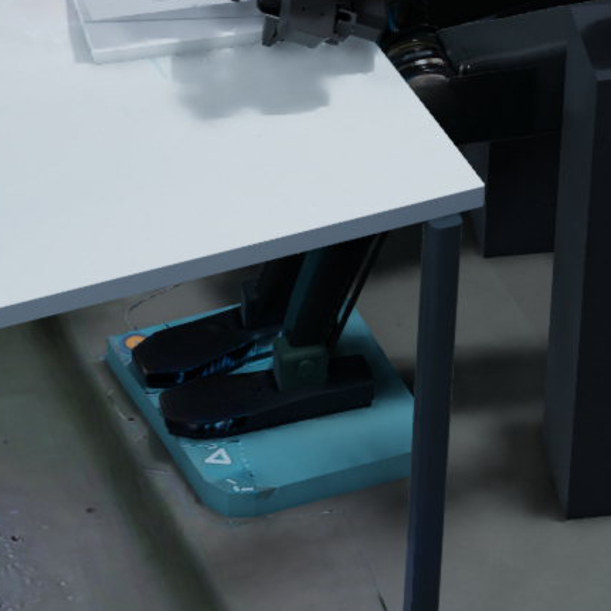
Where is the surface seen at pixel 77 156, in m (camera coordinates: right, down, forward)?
(-0.223, -0.145, 3.610)

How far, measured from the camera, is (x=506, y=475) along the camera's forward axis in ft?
14.336

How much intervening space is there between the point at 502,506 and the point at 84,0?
0.916 m

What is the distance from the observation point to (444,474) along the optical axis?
376.4 centimetres

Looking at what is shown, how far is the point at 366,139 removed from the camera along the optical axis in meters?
3.636

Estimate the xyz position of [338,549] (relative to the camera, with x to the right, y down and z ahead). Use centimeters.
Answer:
(3.8, 28.1, 426.7)

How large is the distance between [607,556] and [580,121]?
1.801 ft

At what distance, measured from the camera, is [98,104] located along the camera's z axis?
144.83 inches

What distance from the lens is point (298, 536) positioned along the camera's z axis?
4.283 metres

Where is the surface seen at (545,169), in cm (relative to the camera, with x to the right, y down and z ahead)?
(30.0, -17.0, 461.6)

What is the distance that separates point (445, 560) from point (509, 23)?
62.6 cm

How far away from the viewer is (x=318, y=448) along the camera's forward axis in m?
4.346

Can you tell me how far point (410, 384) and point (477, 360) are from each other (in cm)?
9.5

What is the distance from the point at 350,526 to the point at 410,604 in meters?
0.437

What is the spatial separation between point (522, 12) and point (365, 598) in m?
0.760

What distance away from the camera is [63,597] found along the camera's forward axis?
420.0 centimetres

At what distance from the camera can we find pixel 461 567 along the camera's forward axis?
167.10 inches

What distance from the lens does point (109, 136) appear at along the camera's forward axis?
3636 mm
